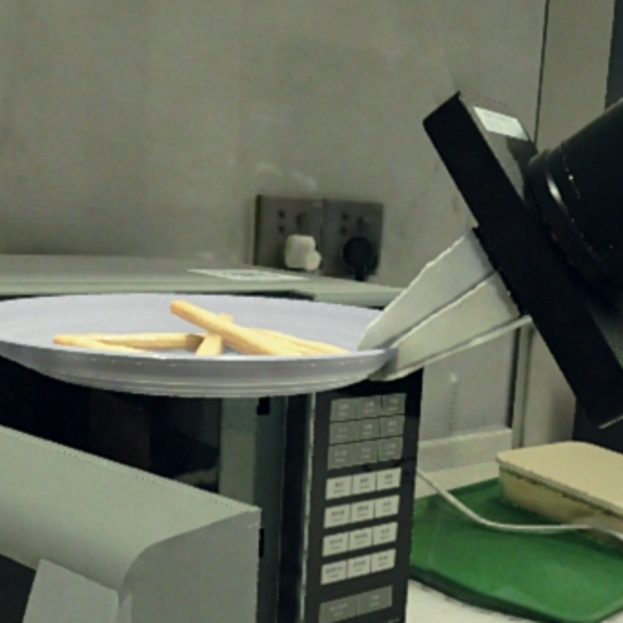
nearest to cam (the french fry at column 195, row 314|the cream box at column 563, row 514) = french fry
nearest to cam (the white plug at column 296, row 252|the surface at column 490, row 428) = white plug at column 296, row 252
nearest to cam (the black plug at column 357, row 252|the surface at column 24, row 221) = surface at column 24, row 221
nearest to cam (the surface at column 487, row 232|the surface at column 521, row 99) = surface at column 487, row 232
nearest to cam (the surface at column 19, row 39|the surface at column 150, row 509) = surface at column 150, row 509
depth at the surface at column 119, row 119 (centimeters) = 89.8
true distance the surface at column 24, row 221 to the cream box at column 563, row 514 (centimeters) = 63.7
